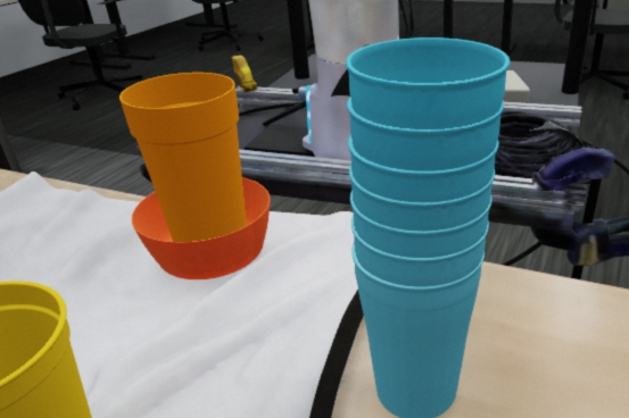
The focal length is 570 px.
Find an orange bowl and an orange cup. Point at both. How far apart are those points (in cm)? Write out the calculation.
Orange bowl: pixel (221, 261), depth ≈ 48.0 cm
Orange cup: pixel (176, 114), depth ≈ 42.0 cm
Difference in the image plane ≈ 11.4 cm
Depth difference = 48.0 − 42.0 = 6.0 cm
Total distance = √(difference in the image plane² + depth difference²) = √(11.4² + 6.0²) = 12.9 cm
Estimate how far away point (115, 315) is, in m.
0.45
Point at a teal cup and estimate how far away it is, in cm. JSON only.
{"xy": [403, 244], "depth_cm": 27.8}
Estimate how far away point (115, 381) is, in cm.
37.8
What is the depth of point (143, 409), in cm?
37.1
